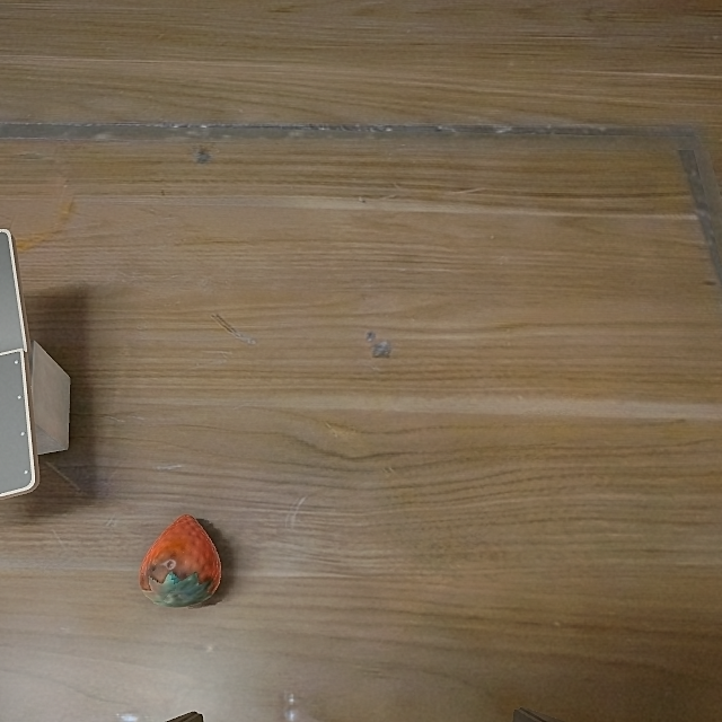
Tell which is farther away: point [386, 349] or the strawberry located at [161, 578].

point [386, 349]

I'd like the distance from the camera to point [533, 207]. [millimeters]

484 mm

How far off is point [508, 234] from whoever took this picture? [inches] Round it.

19 in

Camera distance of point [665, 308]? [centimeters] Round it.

44 cm

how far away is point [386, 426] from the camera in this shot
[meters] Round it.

0.39 m

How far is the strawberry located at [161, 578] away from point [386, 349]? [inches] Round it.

8 in

